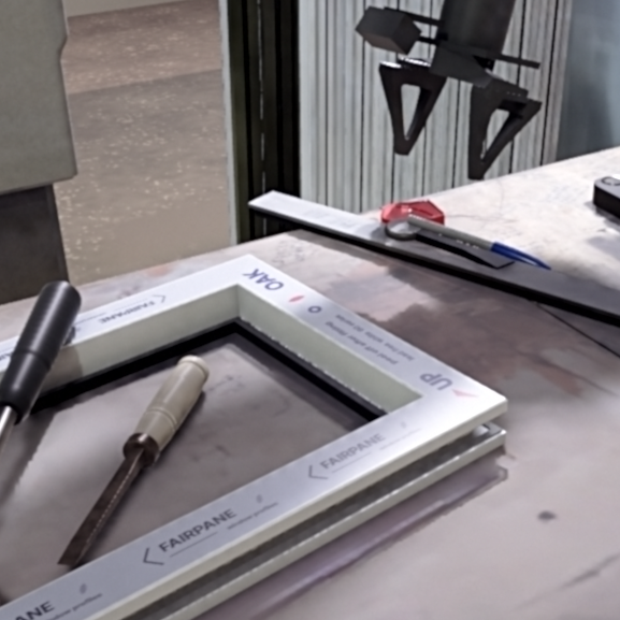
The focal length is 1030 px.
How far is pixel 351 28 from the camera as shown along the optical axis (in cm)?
160.9

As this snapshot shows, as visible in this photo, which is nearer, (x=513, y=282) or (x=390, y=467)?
(x=390, y=467)

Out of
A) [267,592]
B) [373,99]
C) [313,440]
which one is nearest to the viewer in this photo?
[267,592]

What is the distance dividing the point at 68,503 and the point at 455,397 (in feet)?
0.734

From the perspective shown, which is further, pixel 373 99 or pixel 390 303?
pixel 373 99

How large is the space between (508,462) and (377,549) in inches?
4.08

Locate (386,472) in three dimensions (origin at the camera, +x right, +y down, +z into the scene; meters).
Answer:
(0.040, 0.085, 0.540)

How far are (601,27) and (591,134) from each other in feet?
0.687

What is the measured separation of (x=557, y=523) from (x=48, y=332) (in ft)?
1.046

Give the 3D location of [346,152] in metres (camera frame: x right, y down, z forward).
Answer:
(0.061, -0.261, 1.698)

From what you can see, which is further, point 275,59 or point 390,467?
point 275,59

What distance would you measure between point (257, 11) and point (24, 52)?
106.6 cm

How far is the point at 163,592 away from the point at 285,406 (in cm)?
19.3

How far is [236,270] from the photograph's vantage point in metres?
0.744

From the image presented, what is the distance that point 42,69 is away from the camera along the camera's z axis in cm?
89.5

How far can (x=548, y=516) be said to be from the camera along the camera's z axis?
54.3 centimetres

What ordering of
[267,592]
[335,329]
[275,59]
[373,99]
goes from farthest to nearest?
[275,59], [373,99], [335,329], [267,592]

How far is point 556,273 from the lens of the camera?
75.8cm

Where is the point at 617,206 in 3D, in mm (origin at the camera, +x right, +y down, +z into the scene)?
(260, -87, 867)

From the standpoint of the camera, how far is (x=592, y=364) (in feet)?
2.201

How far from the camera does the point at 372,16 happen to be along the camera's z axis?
77.5 cm

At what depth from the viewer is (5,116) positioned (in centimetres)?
89.7

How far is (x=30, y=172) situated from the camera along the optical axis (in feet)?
3.043
